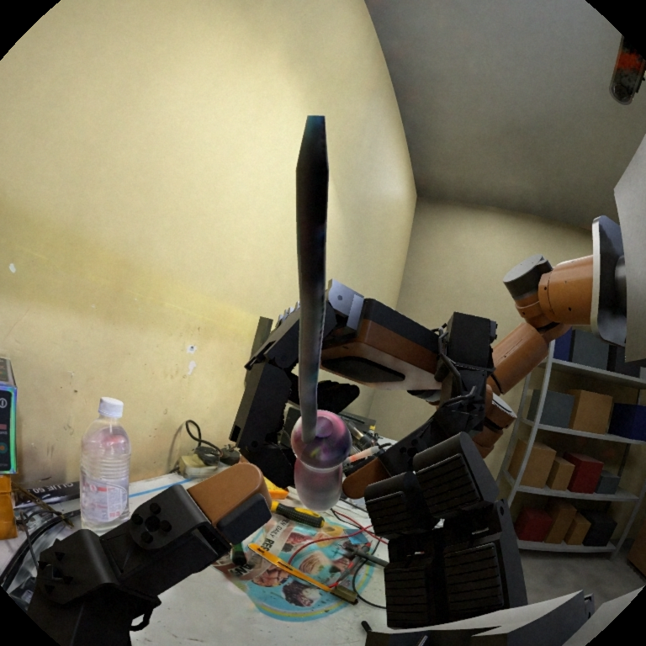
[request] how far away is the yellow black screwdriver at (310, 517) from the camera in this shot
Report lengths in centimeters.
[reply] 42.0 cm
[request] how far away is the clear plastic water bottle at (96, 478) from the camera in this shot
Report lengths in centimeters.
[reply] 20.8 cm
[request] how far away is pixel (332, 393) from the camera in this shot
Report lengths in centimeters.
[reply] 24.1 cm
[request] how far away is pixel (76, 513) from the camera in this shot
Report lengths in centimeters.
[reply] 21.3 cm
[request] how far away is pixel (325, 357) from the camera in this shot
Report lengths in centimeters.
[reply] 25.0 cm
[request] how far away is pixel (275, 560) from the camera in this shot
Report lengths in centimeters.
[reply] 30.4 cm
